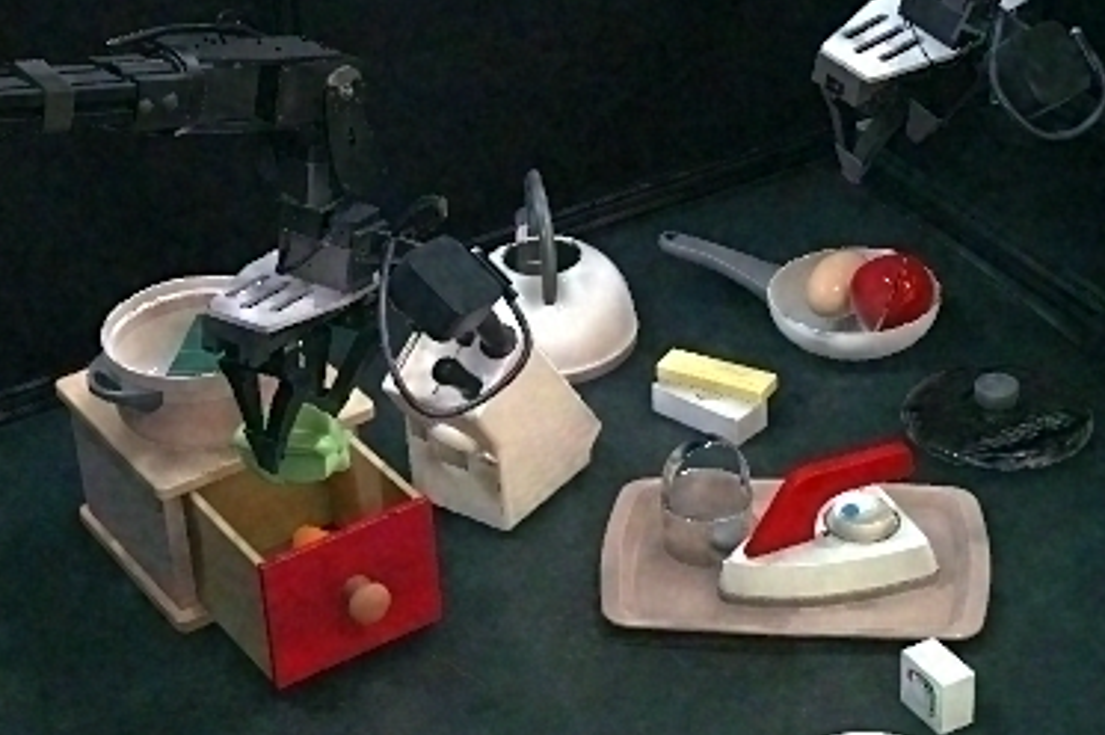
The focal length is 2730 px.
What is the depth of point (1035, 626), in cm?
156.3
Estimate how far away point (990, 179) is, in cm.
199.5
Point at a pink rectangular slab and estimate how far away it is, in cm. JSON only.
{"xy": [964, 597], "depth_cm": 157.9}
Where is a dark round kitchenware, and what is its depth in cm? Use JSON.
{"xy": [1041, 416], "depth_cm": 171.2}
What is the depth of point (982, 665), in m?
1.540
